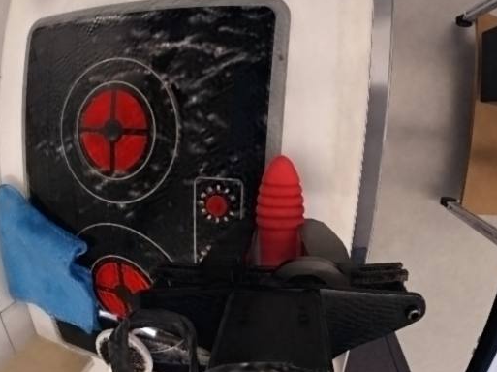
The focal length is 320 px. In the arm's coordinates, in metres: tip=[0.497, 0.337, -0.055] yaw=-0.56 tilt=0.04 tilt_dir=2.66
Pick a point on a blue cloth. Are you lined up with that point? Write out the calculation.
Blue cloth: at (36, 242)
Spot straight below the gripper: (283, 223)
Gap right in the picture ~ -0.178 m
Gap up in the picture ~ -0.019 m
Picture right, in the arm's axes = (cos(yaw), sin(yaw)) = (cos(-0.56), sin(-0.56)) = (0.847, -0.531)
Picture up, in the arm's axes = (-sin(yaw), cos(yaw)) = (0.531, 0.847)
Move = gap right * picture right + gap up * picture up = -0.178 * (0.847, -0.531) + (-0.019) * (0.531, 0.847) = (-0.161, 0.078) m
Goal = tip + move = (0.497, 0.337) + (-0.161, 0.078) = (0.336, 0.415) m
Distance to move = sqrt((-0.161)**2 + 0.078**2) = 0.179 m
Lined up (within 0.02 m)? 0.179 >= 0.02, so no
